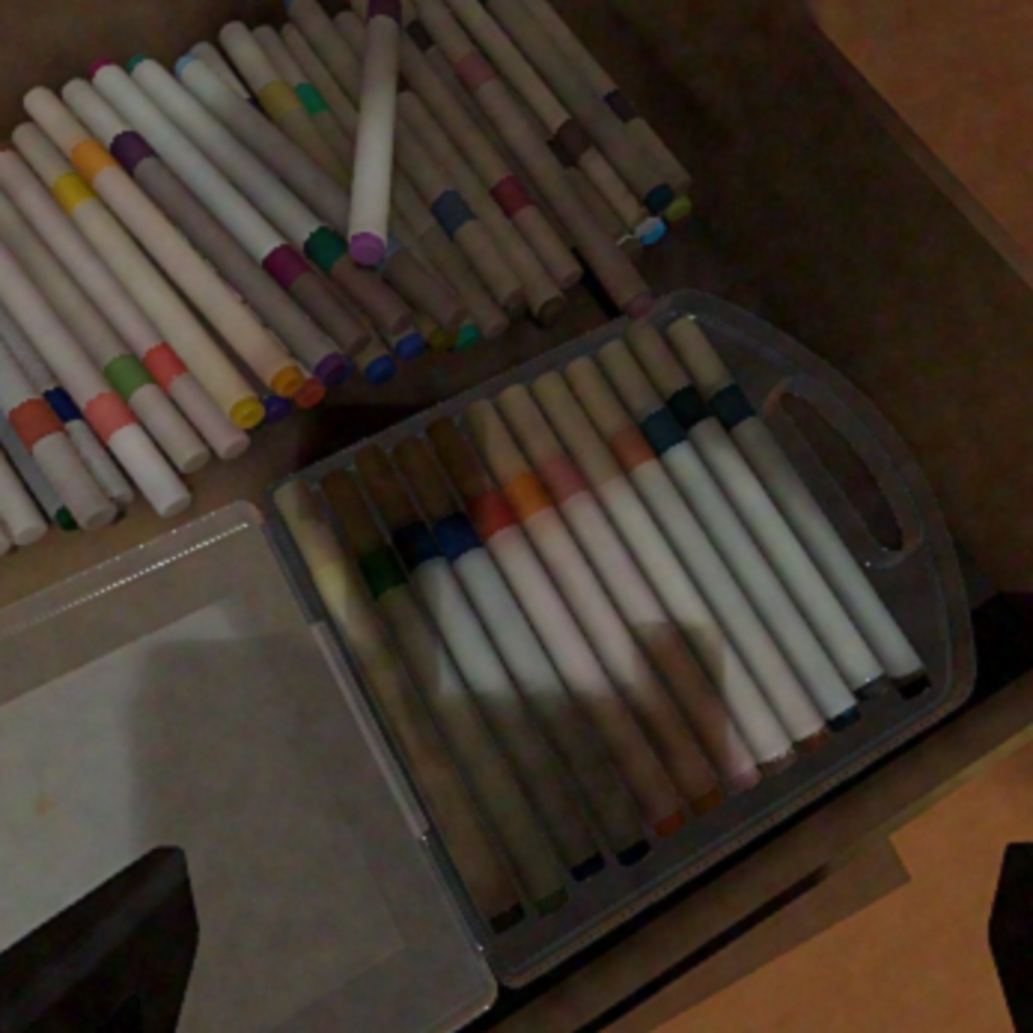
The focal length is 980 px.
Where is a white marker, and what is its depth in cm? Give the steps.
Location: (525, 576)
Opposite edges: (437, 420), (675, 833)
Span in pixels = √((675 − 437)² + (833 − 420)²) = 477 px
Actual span ≈ 12.6 cm
Depth = focal length × actual span / span in pixels = 980 × 12.6 / 477 = 25.9 cm
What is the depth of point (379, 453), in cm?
27.0
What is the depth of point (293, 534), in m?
0.262
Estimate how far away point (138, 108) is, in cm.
29.4
